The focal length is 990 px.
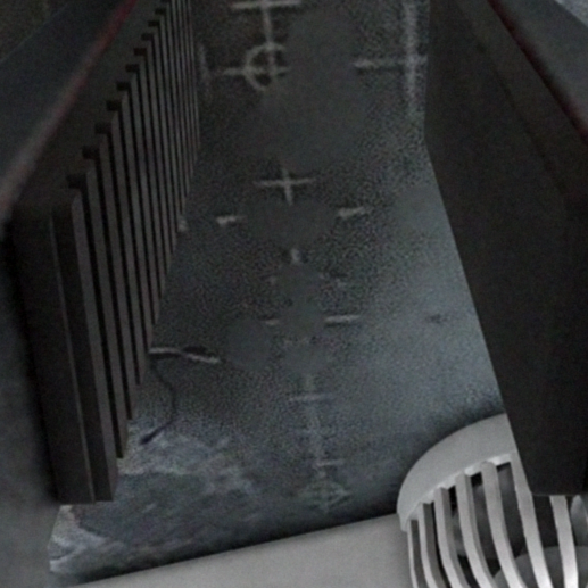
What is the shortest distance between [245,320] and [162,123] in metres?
0.092

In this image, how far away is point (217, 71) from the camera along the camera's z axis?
143 mm

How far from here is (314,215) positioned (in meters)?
0.160

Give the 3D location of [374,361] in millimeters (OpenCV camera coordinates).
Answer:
(15, 12, 182)

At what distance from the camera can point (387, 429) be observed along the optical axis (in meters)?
0.195

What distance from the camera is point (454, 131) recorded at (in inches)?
3.58

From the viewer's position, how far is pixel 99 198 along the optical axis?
61 millimetres

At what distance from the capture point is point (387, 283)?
0.555 ft

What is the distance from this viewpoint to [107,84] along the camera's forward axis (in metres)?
0.070

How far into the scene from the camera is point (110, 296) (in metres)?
0.062

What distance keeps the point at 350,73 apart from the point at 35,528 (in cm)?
10.0

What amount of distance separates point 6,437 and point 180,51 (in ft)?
0.189

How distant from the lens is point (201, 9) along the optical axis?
13.6 cm

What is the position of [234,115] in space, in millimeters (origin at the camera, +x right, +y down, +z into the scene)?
(-9, -27, 147)

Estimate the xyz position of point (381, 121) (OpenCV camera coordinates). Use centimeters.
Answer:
(1.3, -2.6, 14.8)
